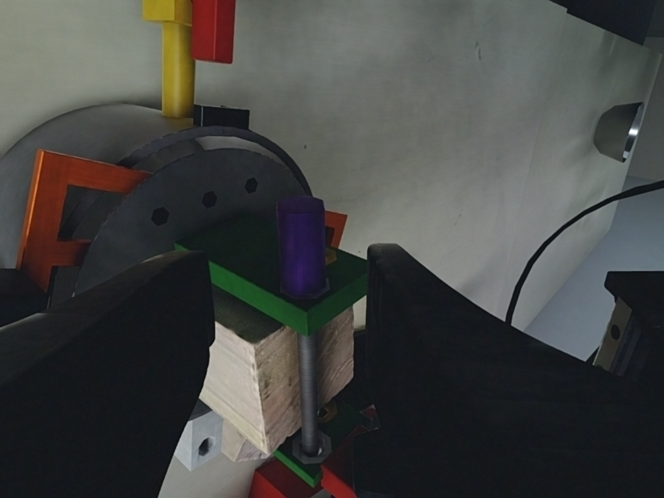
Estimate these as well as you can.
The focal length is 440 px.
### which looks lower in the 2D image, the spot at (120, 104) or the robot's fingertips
The robot's fingertips are lower in the 2D image.

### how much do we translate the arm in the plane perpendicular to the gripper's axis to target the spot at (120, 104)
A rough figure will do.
In the wrist camera view, aligning the jaws with the spot at (120, 104) takes a move of 4 inches left and 1 inch up.

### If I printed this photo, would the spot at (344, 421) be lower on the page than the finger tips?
Yes.

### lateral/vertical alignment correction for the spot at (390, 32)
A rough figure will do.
In its own frame, the gripper should go toward the spot at (390, 32) by 2 inches right and 2 inches up.

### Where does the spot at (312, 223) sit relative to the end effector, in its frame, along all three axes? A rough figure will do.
The TCP reaches the spot at (312, 223) after a tool-frame translation of 0 inches right, 0 inches up and 1 inch forward.

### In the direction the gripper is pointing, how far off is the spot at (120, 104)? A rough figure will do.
Along the tool axis, the spot at (120, 104) sits beyond the tool tip by 5 inches.

